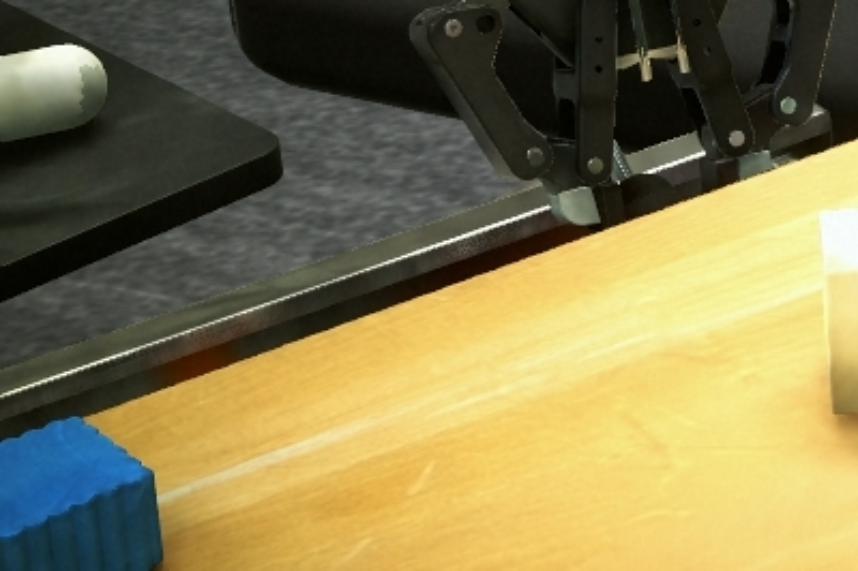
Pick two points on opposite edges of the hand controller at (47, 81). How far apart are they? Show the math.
Real size ≈ 3.1 cm
Opposite edges: (41, 49), (58, 130)
Size in pixels = √((58 − 41)² + (130 − 49)²) = 83 px
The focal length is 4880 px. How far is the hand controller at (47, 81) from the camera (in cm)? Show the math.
Distance from the camera = focal length × real size / size in pixels = 4880 × 3.1 / 83 = 182.3 cm
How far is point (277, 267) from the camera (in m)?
3.440
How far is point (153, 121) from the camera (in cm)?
186.7
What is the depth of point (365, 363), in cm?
138.1
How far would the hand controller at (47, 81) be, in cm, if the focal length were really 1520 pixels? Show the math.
Distance from the camera = focal length × real size / size in pixels = 1520 × 3.1 / 83 = 56.8 cm
